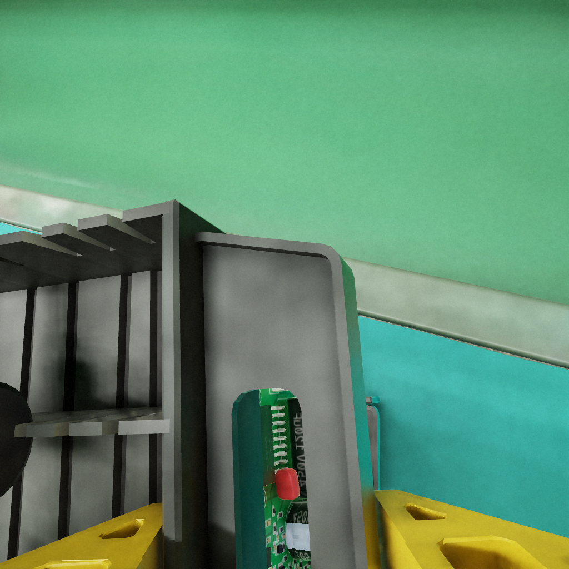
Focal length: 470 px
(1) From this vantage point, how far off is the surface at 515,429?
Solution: 21.2 cm
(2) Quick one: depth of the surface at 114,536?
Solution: 7.5 cm
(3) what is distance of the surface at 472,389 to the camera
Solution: 22.2 cm
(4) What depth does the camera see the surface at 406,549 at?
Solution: 6.5 cm
